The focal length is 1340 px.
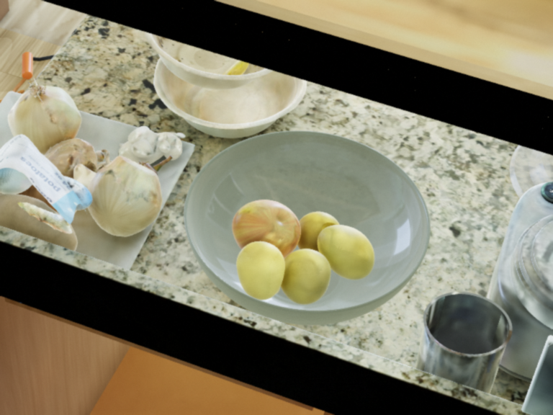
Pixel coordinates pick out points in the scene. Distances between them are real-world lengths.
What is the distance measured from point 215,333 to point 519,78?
20.78 inches

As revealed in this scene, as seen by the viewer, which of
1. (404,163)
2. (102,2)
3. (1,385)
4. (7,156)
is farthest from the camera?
(1,385)

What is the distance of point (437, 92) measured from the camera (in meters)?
1.145

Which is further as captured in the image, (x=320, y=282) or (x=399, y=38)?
(x=320, y=282)

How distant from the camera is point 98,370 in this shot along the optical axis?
2.413m

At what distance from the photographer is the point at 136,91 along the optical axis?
1872 mm

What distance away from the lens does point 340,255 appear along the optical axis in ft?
5.220

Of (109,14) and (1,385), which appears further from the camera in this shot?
(1,385)

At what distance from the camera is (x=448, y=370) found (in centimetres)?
144.2

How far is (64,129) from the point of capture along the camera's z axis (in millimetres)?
1710

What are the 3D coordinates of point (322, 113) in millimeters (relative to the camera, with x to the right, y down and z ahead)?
(64, -131, 1864)

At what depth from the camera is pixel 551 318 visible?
1449mm

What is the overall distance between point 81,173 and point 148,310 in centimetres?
24.8

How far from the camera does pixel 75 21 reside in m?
3.404

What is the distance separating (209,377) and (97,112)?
82.5 cm

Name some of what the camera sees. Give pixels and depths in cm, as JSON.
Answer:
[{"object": "yellow onion", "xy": [128, 196], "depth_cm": 160.8}, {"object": "yellow lemon", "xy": [349, 256], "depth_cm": 159.1}]

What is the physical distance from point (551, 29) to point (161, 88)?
0.717m

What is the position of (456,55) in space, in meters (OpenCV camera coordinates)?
(0.158, -0.133, 1.167)
